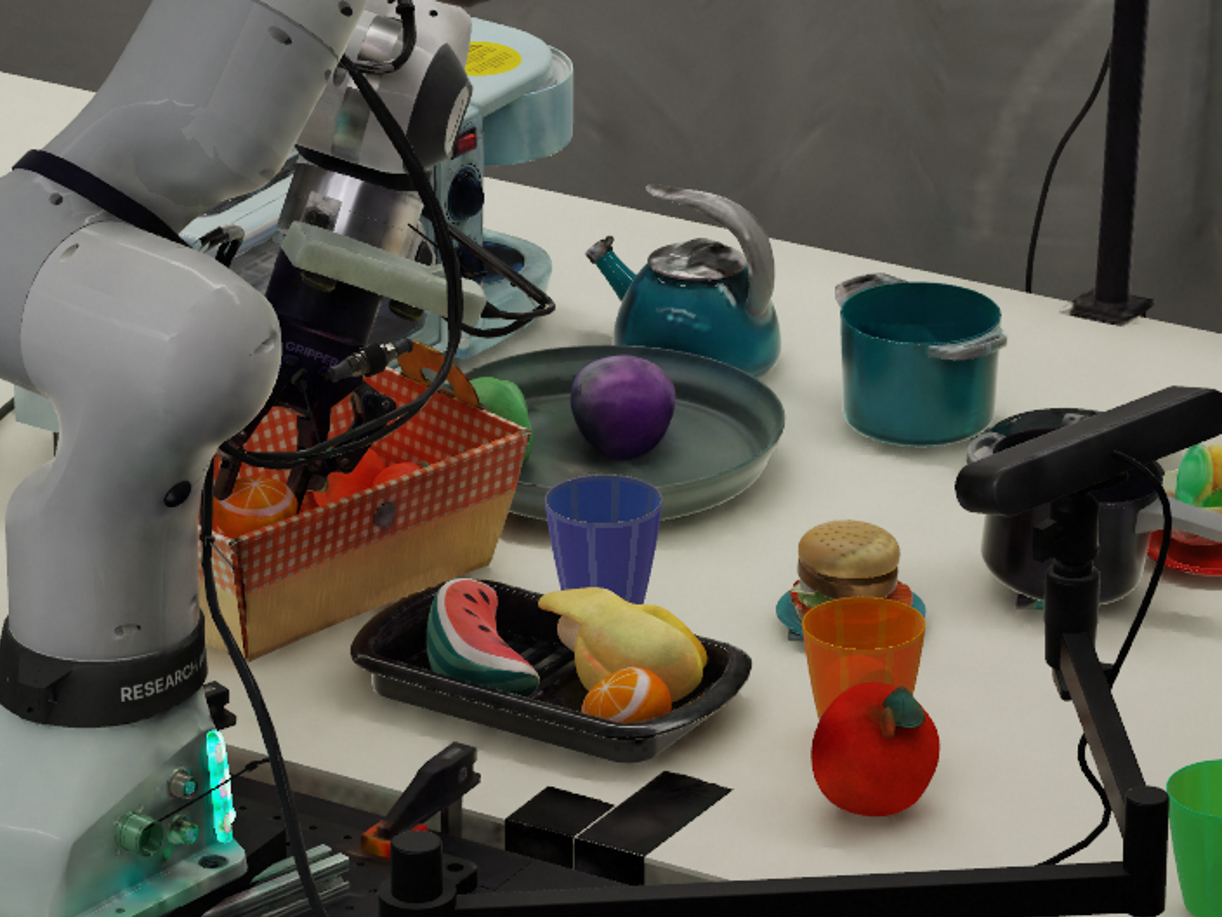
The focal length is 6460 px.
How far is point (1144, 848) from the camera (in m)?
3.475
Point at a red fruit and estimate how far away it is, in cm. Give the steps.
Location: (873, 742)
Edges: (875, 682), (875, 815)
Size in the image = 815 − 682 = 133 px
Physical size ≈ 8.2 cm
Depth = focal length × physical size / size in the image = 6460 × 8.2 / 133 = 398.3 cm
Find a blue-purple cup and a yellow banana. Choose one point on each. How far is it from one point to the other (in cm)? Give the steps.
Blue-purple cup: at (596, 553), depth ≈ 423.0 cm
Yellow banana: at (601, 643), depth ≈ 413.0 cm
Gap in the image plane ≈ 5.7 cm
Depth gap = 423.0 − 413.0 = 10.0 cm
Straight-line distance = √(gap in the image plane² + depth gap²) = √(5.7² + 10.0²) = 11.5 cm
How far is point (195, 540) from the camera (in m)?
3.709
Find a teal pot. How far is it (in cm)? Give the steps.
Location: (913, 337)
Edges: (842, 359), (998, 359)
Size in the image = 998 − 842 = 156 px
Physical size ≈ 10.8 cm
Depth = focal length × physical size / size in the image = 6460 × 10.8 / 156 = 447.2 cm
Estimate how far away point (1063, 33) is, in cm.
520.9
